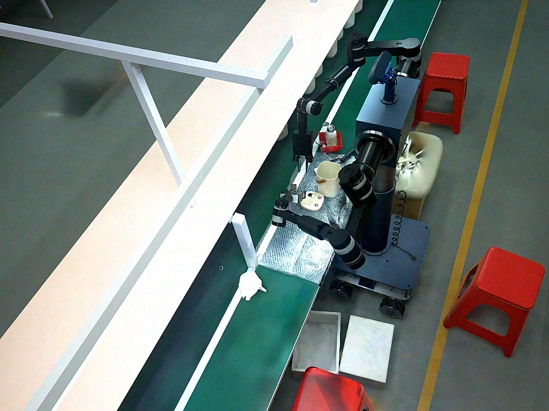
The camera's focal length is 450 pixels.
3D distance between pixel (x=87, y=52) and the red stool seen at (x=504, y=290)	209 centimetres
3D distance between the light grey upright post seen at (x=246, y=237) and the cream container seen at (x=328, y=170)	65 centimetres
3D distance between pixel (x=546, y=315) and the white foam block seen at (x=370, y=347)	105 centimetres
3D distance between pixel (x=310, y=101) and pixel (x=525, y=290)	139 centimetres
